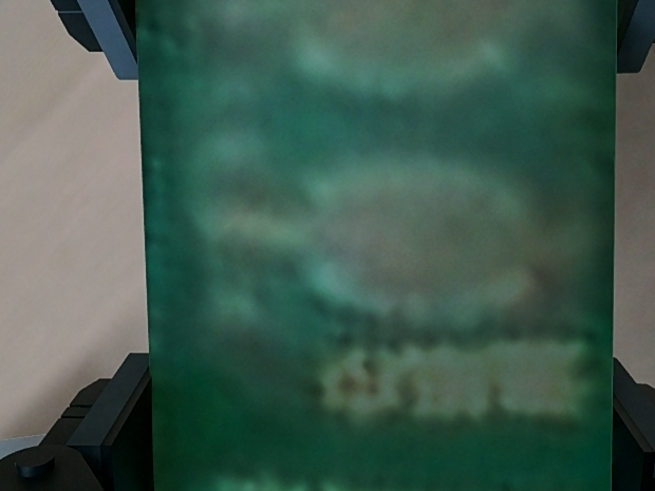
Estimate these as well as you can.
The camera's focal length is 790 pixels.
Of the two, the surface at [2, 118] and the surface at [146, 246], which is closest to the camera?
Should be the surface at [146, 246].
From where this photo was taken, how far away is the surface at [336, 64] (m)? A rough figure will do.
0.13 m.
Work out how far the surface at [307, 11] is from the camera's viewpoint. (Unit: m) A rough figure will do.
Maybe 0.13 m.
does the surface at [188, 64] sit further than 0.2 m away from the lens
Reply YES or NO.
NO
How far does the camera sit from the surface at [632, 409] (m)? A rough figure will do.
Around 0.12 m.
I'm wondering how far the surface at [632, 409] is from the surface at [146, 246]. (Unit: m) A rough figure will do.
The distance is about 0.08 m.
